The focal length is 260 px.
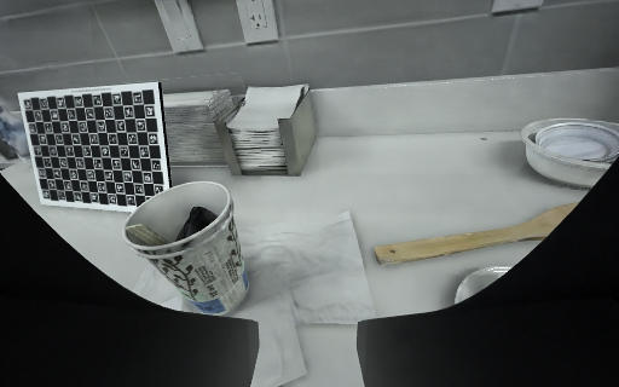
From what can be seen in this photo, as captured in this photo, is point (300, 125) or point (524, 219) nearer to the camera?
point (524, 219)

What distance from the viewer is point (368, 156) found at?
510 mm

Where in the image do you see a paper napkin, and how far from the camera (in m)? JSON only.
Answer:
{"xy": [325, 288], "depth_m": 0.288}

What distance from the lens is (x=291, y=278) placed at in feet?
0.995

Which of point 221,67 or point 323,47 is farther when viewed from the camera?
point 221,67

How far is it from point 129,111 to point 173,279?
1.040 ft

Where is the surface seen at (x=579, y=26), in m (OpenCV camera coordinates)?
(0.442, -0.274, 0.428)

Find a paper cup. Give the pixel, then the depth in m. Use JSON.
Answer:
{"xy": [219, 278], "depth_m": 0.240}

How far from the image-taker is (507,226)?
0.328 m

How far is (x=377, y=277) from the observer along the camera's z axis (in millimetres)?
292

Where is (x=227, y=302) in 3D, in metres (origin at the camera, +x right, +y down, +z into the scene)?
(-0.083, 0.111, 0.266)

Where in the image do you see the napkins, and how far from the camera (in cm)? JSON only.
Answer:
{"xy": [248, 162], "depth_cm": 49.5}

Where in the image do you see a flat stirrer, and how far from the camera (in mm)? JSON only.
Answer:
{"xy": [143, 230], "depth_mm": 177}

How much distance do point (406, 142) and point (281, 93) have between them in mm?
277

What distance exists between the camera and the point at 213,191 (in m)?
0.261

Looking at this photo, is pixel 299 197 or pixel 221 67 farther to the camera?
pixel 221 67

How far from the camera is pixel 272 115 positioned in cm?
49.2

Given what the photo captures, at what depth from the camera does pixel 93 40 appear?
593mm

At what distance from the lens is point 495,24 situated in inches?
17.60

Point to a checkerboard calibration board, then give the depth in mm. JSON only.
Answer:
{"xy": [115, 169], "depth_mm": 439}

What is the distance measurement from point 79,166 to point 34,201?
0.571 ft

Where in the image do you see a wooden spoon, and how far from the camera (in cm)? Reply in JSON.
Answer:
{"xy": [422, 250], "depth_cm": 30.3}

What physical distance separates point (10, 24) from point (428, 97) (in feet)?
3.129
